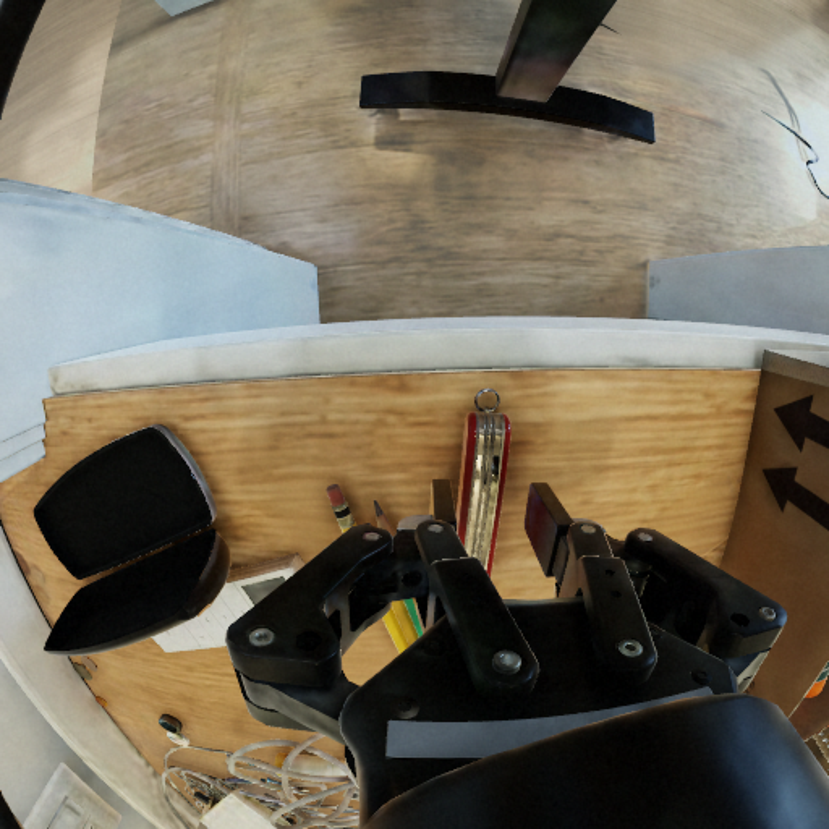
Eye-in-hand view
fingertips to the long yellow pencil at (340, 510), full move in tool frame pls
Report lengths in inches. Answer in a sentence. Shift 2.5 inches left, 0.5 inches down and 0.6 inches forward.
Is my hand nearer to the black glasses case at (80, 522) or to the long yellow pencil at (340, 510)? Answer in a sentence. Pretty sure it's the long yellow pencil.
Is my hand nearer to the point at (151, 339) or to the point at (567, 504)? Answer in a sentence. Pretty sure it's the point at (567, 504).
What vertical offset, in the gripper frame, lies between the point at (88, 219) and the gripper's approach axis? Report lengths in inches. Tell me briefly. About 6.1 inches up.
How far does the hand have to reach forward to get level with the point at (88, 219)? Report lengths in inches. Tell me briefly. 3.1 inches more.
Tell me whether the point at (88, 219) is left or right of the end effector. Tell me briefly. Going by the photo, left.
